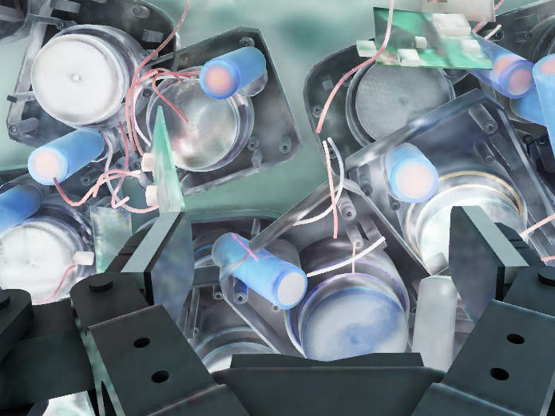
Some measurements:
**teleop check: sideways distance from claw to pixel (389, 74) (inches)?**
right by 1.6

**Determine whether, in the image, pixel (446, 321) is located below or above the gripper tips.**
below

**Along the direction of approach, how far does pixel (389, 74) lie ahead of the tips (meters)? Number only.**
0.158

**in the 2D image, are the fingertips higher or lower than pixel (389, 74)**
lower

